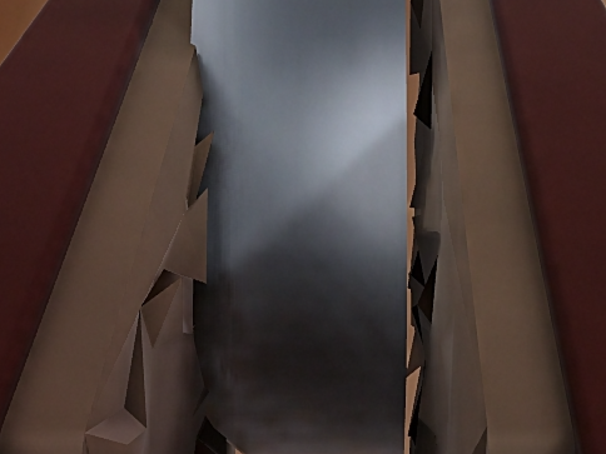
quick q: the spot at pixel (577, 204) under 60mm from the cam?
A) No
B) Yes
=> B
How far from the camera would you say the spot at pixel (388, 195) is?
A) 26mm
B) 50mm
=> B
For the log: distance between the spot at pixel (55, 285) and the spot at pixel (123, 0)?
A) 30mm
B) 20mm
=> B
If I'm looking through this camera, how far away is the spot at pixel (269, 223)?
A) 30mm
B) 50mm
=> B
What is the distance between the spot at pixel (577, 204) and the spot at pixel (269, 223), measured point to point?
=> 13mm.
